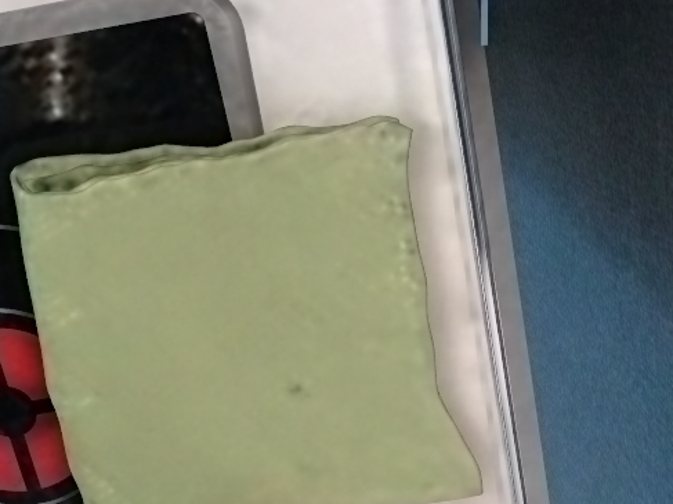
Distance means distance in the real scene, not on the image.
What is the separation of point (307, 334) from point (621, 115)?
1.182ft

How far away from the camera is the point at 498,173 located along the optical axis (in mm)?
927

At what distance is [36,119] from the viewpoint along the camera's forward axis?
22.4cm

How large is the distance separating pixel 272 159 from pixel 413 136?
37 mm

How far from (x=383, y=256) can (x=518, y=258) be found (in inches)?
28.21

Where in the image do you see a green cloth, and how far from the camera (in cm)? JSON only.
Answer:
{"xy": [277, 362], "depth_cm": 23.6}

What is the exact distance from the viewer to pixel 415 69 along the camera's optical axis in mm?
224

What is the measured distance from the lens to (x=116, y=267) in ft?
0.75

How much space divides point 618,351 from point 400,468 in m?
0.43

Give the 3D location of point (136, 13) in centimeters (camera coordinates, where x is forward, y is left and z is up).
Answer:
(21.6, 4.8, 5.8)

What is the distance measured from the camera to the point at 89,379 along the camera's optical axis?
23.9 centimetres

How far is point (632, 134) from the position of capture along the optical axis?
1.705 ft

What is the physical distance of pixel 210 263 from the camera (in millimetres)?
228

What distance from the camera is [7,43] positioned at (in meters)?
0.22

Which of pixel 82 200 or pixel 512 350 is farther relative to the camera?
pixel 512 350

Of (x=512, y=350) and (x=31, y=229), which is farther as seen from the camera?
(x=512, y=350)

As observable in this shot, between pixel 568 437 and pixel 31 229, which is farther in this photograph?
pixel 568 437

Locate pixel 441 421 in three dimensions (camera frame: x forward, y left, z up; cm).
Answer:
(24.7, -2.8, -4.6)
